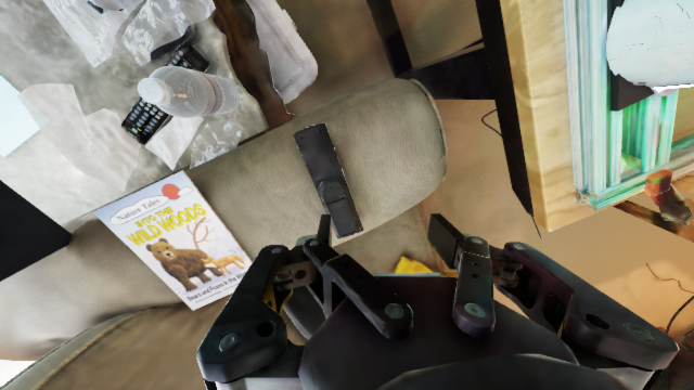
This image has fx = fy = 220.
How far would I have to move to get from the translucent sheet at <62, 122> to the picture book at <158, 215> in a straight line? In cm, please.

Roughly 29.0cm.

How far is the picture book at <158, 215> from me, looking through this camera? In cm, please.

Estimated at 34.9cm.

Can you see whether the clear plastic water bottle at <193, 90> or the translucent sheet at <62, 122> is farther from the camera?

The translucent sheet.

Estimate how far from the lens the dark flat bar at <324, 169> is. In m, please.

Roughly 0.336m.

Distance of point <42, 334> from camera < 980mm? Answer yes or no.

Yes.

